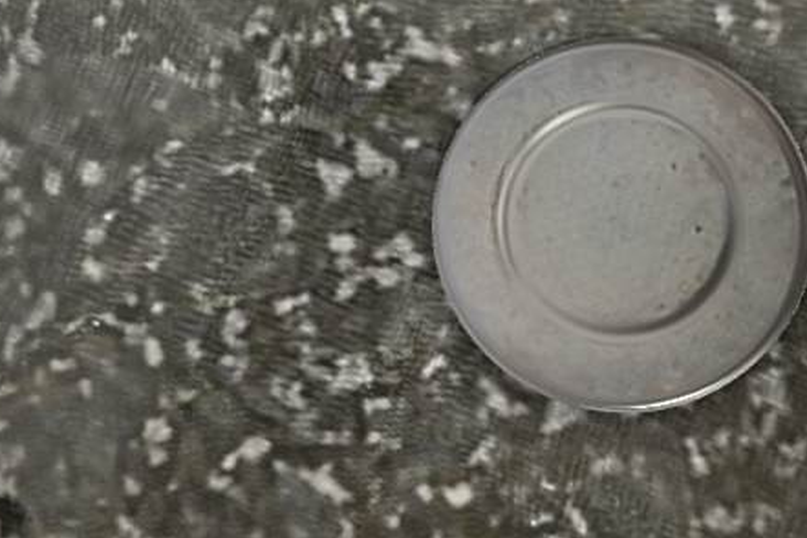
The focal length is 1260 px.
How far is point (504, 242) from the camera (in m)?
0.33
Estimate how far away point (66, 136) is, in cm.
35.2
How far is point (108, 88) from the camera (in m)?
0.35
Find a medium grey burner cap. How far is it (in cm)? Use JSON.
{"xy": [619, 187], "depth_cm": 33.2}
